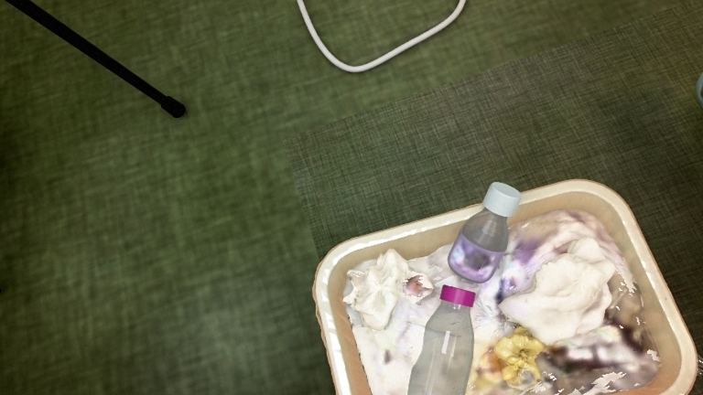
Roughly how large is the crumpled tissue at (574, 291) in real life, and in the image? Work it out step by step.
True span ≈ 10.1 cm
Edge pixels: (528, 329), (612, 262)
Apparent span = √((612 − 528)² + (329 − 262)²) = 107 px
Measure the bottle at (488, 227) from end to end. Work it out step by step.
True span ≈ 10.6 cm
Edge pixels: (463, 278), (509, 186)
Apparent span = √((509 − 463)² + (278 − 186)²) = 103 px
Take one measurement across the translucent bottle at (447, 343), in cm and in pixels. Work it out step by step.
True span ≈ 5.1 cm
Edge pixels: (422, 338), (473, 350)
Apparent span = √((473 − 422)² + (350 − 338)²) = 52 px
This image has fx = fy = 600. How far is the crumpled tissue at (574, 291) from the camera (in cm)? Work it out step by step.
Depth = focal length × true span ÷ apparent span = 600 × 10.1 ÷ 107 = 56.6 cm
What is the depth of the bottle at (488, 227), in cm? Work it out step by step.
Depth = focal length × true span ÷ apparent span = 600 × 10.6 ÷ 103 = 61.7 cm
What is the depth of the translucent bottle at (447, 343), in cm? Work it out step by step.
Depth = focal length × true span ÷ apparent span = 600 × 5.1 ÷ 52 = 58.8 cm
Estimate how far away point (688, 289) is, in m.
0.919
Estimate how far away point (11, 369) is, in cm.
98.9
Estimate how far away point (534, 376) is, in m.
0.581
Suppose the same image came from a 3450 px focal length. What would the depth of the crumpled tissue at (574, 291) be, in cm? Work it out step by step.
Depth = focal length × true span ÷ apparent span = 3450 × 10.1 ÷ 107 = 325.7 cm
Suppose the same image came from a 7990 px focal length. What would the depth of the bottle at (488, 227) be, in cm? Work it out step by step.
Depth = focal length × true span ÷ apparent span = 7990 × 10.6 ÷ 103 = 822.3 cm
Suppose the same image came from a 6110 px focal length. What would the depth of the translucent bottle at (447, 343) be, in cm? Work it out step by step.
Depth = focal length × true span ÷ apparent span = 6110 × 5.1 ÷ 52 = 599.2 cm
